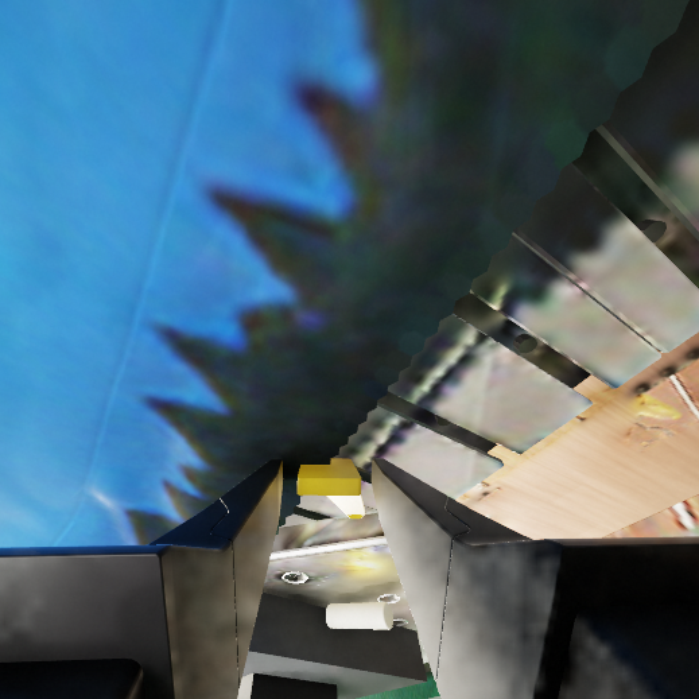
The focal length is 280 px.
1. What's the depth to the spot at pixel (462, 232), in cm?
Approx. 7 cm
2. Determine whether the spot at pixel (278, 538) is positioned at a distance of less than 9 cm from the camera. (Y/N)
N
3. Which is nearer to the camera, would you say: the spot at pixel (111, 179) or the spot at pixel (265, 414)?
The spot at pixel (111, 179)
4. Guess how far the spot at pixel (446, 310) is from the lens. In cm, please.
Approx. 8 cm
5. If I'm looking through this camera, how far away is the spot at pixel (447, 272), in cm?
Approx. 7 cm
6. How far off is the spot at pixel (16, 484) from whoever took this picture, in cm?
Approx. 10 cm
7. How far is the spot at pixel (462, 232) from the spot at pixel (16, 484), in cm?
Approx. 19 cm
8. What is the true 3D distance from the spot at pixel (265, 414) to the spot at pixel (446, 310), in cm?
Approx. 6 cm
